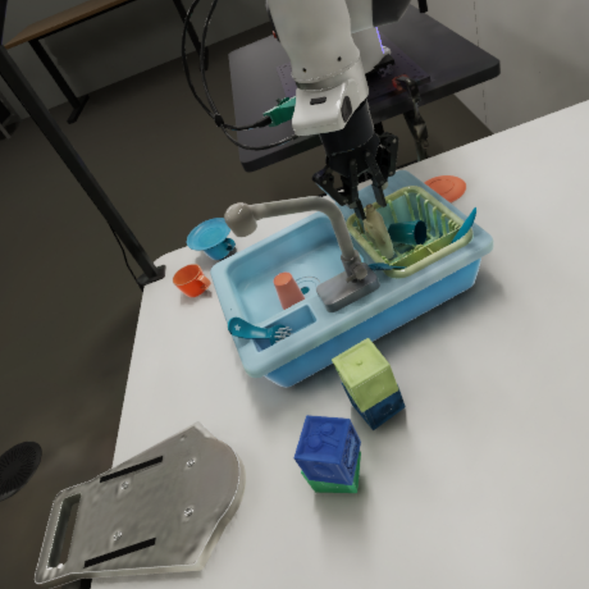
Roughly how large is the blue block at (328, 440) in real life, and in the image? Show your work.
Physical size ≈ 7.5 cm
Edges: (321, 481), (333, 417)
Size in the image = √((333 − 321)² + (481 − 417)²) = 65 px
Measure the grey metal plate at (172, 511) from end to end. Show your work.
Physical size ≈ 28.9 cm
Edges: (34, 580), (245, 471)
Size in the image = √((245 − 34)² + (580 − 471)²) = 237 px
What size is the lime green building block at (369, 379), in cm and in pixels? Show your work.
Physical size ≈ 7.5 cm
Edges: (350, 348), (382, 400)
Size in the image = √((382 − 350)² + (400 − 348)²) = 61 px
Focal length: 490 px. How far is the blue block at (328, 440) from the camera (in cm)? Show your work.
Depth = focal length × physical size ÷ size in the image = 490 × 7.5 ÷ 65 = 56.5 cm
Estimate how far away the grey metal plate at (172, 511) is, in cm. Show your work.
Depth = focal length × physical size ÷ size in the image = 490 × 28.9 ÷ 237 = 59.8 cm
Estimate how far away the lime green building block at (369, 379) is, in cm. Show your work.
Depth = focal length × physical size ÷ size in the image = 490 × 7.5 ÷ 61 = 60.2 cm
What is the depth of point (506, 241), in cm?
81.6
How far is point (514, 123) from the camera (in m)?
2.006
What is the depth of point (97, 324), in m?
2.146
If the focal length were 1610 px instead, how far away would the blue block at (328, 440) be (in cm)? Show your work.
Depth = focal length × physical size ÷ size in the image = 1610 × 7.5 ÷ 65 = 185.8 cm
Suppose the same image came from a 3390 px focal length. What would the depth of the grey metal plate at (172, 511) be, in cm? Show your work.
Depth = focal length × physical size ÷ size in the image = 3390 × 28.9 ÷ 237 = 413.4 cm
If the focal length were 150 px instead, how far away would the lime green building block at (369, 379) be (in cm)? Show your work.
Depth = focal length × physical size ÷ size in the image = 150 × 7.5 ÷ 61 = 18.4 cm
